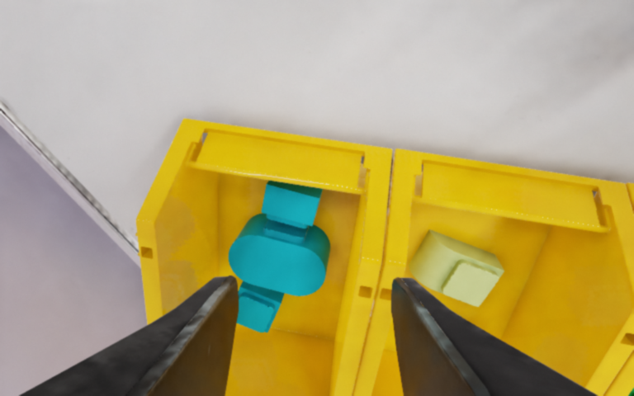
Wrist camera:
### Relative to the gripper, how far over to the left or right is the blue oval toy brick near (283, 247)?
0.020 m left.

### How far must you still advance to be level with the blue oval toy brick near (283, 247)?
0.109 m.

### is the light green toy brick near (480, 271) left of the jaws
No.

